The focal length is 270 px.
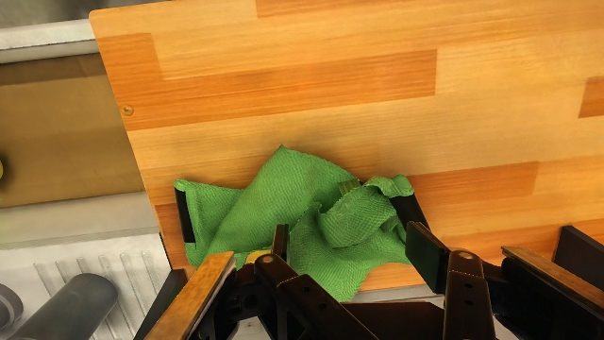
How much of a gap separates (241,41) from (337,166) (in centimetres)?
10.8

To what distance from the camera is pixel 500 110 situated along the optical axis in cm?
20.0

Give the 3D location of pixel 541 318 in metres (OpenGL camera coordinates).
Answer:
(0.091, -0.056, -0.104)

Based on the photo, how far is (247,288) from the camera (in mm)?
107

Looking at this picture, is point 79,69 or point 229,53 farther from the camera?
point 79,69

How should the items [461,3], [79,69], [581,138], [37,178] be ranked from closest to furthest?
[461,3] < [581,138] < [79,69] < [37,178]

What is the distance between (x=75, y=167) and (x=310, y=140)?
0.902 feet

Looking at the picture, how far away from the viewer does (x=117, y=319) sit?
25.5 cm

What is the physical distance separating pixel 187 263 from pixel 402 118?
0.212m

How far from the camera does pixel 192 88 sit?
18.8 cm

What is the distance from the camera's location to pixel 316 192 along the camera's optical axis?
0.201 m

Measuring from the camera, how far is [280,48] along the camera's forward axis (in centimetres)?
18.1

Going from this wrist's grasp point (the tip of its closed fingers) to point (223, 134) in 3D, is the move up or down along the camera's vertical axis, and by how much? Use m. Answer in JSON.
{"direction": "up", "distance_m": 0.063}

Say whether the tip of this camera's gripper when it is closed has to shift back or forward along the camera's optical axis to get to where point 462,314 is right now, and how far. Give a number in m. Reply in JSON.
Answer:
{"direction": "back", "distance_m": 0.091}

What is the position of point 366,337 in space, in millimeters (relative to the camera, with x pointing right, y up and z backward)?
(16, -42, -69)

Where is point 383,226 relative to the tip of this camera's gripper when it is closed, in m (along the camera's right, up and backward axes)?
(0.037, -0.006, -0.048)

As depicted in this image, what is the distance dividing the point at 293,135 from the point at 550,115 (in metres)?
0.191

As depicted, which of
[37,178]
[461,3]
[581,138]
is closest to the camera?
[461,3]

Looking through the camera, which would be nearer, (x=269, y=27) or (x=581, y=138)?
(x=269, y=27)

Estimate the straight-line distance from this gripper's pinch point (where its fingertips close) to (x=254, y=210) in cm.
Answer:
6.1

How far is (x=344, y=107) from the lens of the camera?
196mm

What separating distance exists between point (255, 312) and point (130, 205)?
0.803 feet

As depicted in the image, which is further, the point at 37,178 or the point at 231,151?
the point at 37,178

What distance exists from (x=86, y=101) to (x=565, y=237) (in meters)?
0.456

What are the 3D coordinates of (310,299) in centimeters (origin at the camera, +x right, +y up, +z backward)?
(0.2, -3.9, -8.3)

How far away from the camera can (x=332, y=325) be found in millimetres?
73

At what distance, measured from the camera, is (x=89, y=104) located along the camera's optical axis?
0.895 feet
